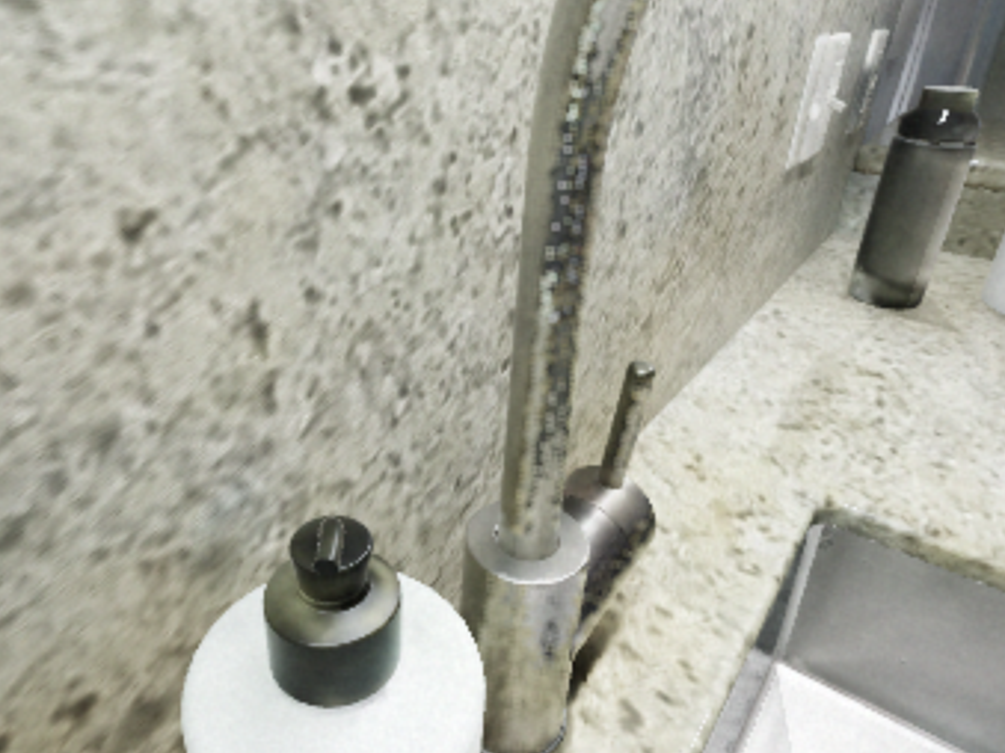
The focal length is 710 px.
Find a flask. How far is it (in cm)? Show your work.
Pixel: (887, 256)
Edge pixels: (879, 307), (952, 86)
Apparent size = sqrt((952 - 879)^2 + (307 - 86)^2) = 233 px
Physical size ≈ 22.1 cm
Depth = focal length * physical size / apparent size = 710 * 22.1 / 233 = 67.3 cm
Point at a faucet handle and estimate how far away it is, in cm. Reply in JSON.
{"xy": [603, 484], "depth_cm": 34.3}
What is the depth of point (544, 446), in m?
0.25
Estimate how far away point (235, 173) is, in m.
0.18
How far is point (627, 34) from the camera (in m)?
0.18
